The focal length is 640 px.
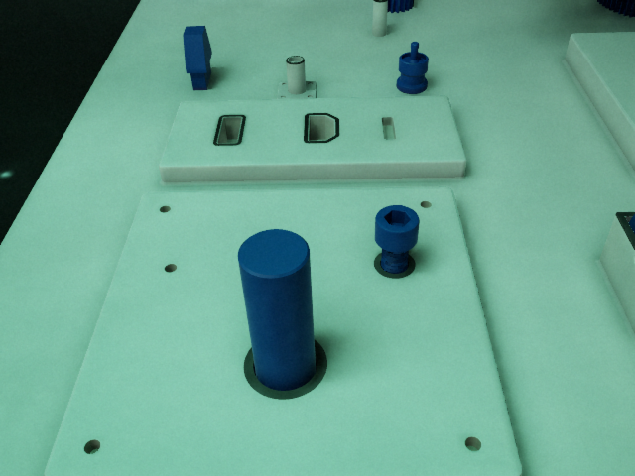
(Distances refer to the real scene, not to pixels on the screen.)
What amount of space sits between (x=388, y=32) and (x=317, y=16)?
0.04 m

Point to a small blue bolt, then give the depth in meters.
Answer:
(396, 227), 0.181 meters

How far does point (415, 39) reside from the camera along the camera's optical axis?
0.34 meters

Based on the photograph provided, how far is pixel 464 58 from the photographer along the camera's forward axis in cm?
31.9

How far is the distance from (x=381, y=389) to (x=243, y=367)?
0.04 metres

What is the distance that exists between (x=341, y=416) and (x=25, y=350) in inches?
3.82

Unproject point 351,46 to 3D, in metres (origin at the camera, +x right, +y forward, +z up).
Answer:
(0.018, 0.333, 0.101)

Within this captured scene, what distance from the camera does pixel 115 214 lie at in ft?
0.76

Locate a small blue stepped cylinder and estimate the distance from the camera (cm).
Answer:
(416, 70), 28.5 cm

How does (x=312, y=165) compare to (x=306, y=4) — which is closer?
(x=312, y=165)

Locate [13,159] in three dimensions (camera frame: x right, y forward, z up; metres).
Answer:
(-0.131, 0.274, 0.034)

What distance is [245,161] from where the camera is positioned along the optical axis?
0.24 metres

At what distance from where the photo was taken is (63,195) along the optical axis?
0.24m

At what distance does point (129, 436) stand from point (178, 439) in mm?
12

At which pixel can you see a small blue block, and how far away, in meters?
[199,71], 0.294 meters

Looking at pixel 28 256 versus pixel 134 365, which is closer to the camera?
pixel 134 365

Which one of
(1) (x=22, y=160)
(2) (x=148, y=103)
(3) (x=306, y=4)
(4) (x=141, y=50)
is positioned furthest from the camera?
(3) (x=306, y=4)

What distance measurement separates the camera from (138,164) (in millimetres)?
257

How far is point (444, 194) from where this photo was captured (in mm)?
221

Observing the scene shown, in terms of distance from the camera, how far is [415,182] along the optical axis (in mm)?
242
